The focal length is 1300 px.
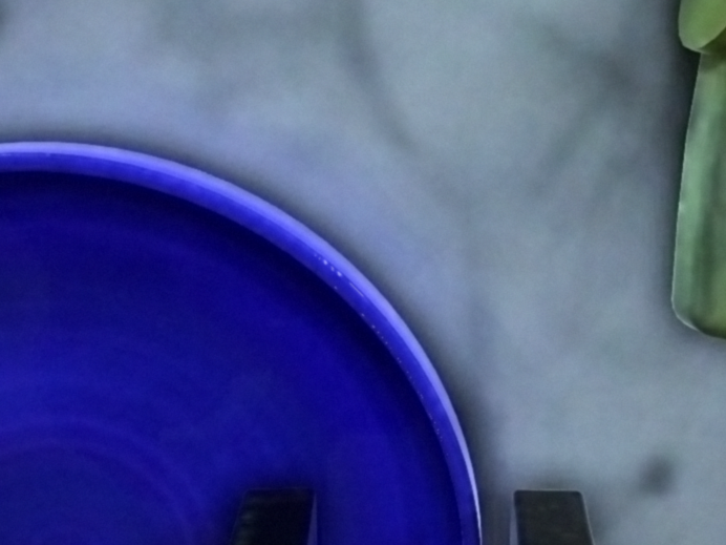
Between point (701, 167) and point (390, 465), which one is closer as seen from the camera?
point (701, 167)

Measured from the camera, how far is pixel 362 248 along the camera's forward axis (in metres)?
0.13

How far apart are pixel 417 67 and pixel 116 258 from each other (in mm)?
35

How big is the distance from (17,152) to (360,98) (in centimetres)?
3.3

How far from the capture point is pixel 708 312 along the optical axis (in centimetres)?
11.3

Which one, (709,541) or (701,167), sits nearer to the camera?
(701,167)

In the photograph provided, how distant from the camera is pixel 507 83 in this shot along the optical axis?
12.6cm

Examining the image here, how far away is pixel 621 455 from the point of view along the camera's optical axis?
0.446 feet

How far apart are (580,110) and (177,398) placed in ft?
0.16

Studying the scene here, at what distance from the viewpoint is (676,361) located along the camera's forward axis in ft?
0.44

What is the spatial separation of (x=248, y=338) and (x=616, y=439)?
0.04 m

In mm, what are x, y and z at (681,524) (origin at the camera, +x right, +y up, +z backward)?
(34, -27, -138)

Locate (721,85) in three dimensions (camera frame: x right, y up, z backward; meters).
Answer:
(0.031, 0.016, -0.113)

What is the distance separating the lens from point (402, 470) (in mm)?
135

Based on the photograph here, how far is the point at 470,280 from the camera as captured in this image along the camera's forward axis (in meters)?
0.13

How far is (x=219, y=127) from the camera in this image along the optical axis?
12.9cm

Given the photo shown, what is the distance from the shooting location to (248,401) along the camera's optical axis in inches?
5.24

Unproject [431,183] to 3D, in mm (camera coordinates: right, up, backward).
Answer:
(7, 9, -129)

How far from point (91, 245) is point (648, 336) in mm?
57

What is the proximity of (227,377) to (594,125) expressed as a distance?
0.04 meters
